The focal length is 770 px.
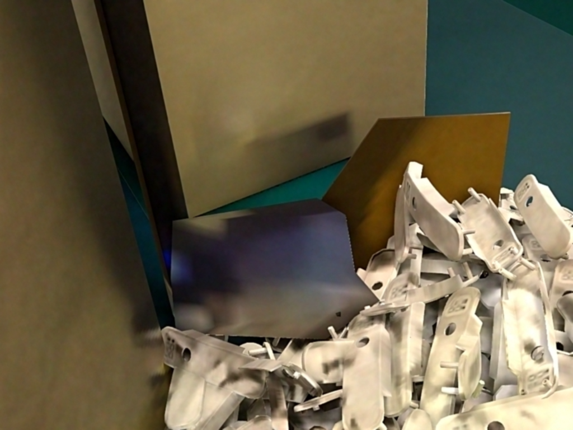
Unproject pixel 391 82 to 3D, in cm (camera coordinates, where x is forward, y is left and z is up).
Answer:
(75.3, -10.4, 13.1)

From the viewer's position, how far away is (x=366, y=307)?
1.503 feet

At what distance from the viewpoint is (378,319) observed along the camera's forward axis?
1.507 feet

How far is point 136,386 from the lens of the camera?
46.7cm

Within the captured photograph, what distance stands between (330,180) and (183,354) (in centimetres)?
31.0

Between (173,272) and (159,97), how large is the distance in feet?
0.39

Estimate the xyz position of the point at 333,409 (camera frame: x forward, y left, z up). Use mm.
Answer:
(453, -28, -115)

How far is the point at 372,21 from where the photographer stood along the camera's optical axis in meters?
0.70

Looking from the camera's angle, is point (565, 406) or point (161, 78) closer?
point (565, 406)

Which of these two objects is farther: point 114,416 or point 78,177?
point 114,416

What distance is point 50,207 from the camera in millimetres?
359

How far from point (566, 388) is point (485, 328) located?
0.374 ft

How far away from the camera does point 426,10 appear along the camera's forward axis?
0.72 meters

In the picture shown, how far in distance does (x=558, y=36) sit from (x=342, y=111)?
367 mm

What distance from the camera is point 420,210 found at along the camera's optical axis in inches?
19.18

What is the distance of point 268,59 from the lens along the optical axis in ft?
2.20

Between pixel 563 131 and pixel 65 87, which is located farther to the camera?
pixel 563 131

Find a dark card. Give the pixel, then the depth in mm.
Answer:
[272,258], 507 mm
